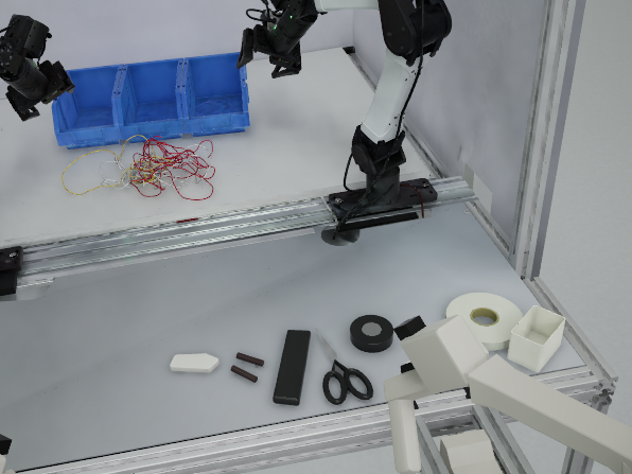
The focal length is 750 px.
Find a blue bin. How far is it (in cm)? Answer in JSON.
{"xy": [225, 103], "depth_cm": 190.5}
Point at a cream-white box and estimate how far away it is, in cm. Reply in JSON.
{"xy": [531, 345], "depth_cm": 104.8}
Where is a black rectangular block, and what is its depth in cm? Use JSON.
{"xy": [293, 380], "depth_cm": 108.5}
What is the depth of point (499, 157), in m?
1.35
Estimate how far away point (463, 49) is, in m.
1.42
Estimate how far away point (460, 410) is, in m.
1.04
